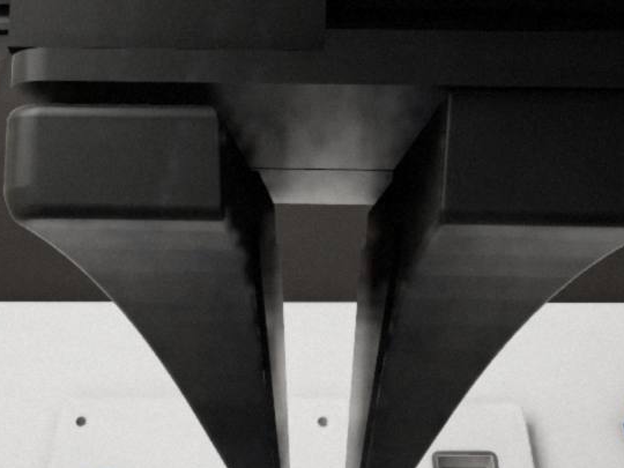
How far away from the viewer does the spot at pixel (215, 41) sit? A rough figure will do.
~7 cm

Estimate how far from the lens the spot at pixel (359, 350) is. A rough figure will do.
~15 cm

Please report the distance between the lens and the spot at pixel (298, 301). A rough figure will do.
~34 cm

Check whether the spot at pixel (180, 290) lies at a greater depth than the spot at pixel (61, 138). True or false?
true

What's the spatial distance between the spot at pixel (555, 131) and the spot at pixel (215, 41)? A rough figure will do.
~3 cm

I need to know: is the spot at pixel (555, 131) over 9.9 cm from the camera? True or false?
false

